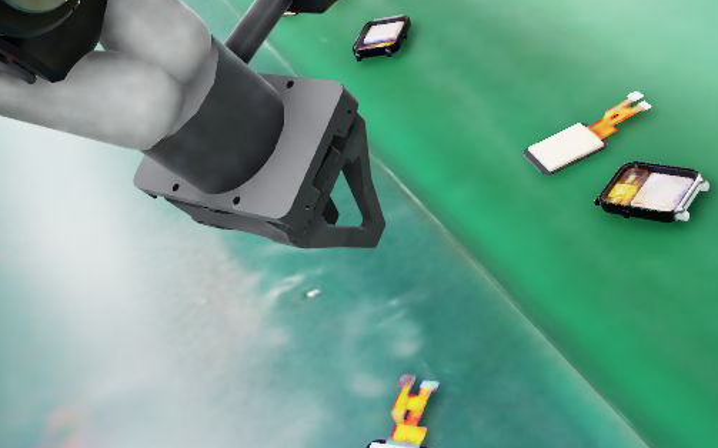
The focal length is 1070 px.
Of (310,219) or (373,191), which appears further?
(373,191)

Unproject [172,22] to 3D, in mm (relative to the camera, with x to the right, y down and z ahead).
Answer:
(-73, -79, 418)

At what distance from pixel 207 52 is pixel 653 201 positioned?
25.1 cm

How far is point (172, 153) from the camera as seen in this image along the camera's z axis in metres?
0.432

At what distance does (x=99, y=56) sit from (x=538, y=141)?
30.4 cm

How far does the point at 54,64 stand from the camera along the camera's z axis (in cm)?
39.9

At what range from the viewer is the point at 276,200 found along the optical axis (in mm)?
440

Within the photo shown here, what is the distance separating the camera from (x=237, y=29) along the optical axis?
1.521 ft

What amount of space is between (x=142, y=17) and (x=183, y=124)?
4.4cm

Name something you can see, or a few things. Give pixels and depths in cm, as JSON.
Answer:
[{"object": "black housing", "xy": [665, 183], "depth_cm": 55.7}, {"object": "component", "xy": [404, 431], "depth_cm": 48.7}]

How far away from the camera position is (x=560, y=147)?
0.621m

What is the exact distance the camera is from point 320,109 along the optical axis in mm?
448

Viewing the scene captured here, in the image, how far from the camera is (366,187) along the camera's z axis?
0.509 metres

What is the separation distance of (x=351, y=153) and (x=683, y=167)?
0.191 m

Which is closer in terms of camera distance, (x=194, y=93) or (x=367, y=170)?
(x=194, y=93)

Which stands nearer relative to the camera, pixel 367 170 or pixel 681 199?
pixel 367 170

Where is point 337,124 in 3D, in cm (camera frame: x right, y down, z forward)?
(-0.9, -4.2, 44.7)

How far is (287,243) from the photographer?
1.529ft
